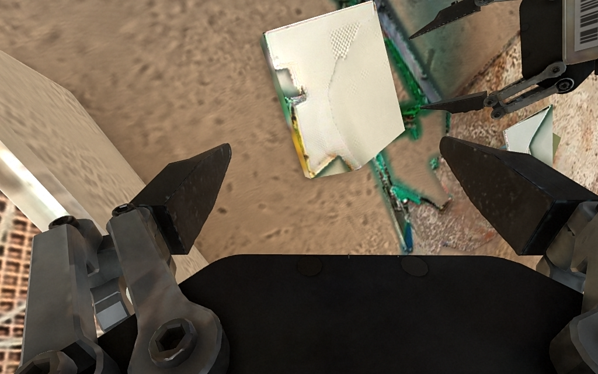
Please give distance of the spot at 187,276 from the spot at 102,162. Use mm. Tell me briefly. I'd say 108 millimetres.
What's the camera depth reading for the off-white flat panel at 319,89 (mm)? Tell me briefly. The camera is 269 millimetres from the off-white flat panel at 319,89.
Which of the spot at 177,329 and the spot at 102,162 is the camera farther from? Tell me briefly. The spot at 102,162 is the more distant one.
